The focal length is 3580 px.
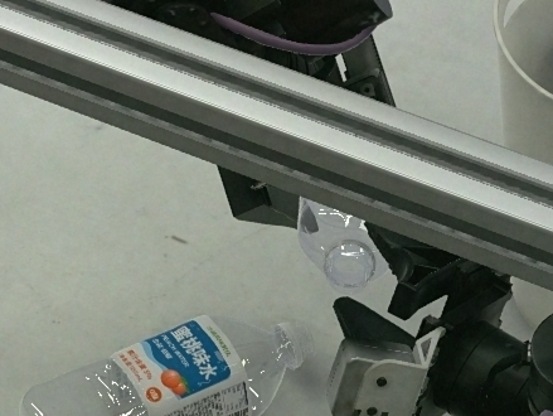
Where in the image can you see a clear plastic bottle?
(192, 371)

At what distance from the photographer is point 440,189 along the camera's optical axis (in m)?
1.213

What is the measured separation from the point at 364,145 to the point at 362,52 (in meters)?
0.922

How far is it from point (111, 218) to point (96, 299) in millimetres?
75

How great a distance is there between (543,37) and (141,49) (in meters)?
1.101

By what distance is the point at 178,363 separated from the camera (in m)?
2.299

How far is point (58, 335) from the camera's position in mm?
2405

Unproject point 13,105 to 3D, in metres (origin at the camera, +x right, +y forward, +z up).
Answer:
(-0.188, 2.557, 0.073)

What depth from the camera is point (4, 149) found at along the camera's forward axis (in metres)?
2.527

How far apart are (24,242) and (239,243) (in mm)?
149

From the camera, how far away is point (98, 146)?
2.526 m

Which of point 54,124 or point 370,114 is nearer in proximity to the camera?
point 370,114

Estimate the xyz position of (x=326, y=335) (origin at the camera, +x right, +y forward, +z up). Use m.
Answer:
(0.034, 2.398, -0.086)

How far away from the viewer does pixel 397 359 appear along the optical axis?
1.972 meters

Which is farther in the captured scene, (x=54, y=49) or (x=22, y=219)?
(x=22, y=219)

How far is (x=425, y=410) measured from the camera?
2043 millimetres

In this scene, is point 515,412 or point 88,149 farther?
point 88,149

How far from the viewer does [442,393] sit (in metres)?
2.036
